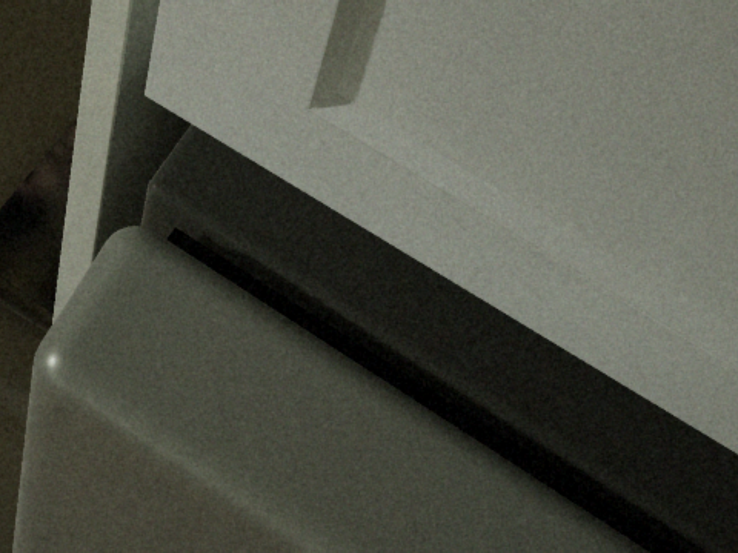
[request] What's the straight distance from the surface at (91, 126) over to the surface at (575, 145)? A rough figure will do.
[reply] 26 centimeters
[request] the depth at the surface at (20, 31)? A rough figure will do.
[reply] 202 centimeters
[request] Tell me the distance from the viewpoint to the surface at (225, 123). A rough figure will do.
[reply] 100 centimeters
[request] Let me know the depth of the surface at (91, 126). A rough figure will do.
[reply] 111 centimeters
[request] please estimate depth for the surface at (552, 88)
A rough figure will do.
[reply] 88 centimeters
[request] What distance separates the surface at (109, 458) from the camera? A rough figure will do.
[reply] 103 centimeters
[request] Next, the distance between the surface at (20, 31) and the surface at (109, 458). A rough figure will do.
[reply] 102 centimeters
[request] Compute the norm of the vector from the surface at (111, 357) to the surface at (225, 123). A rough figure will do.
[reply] 8 centimeters
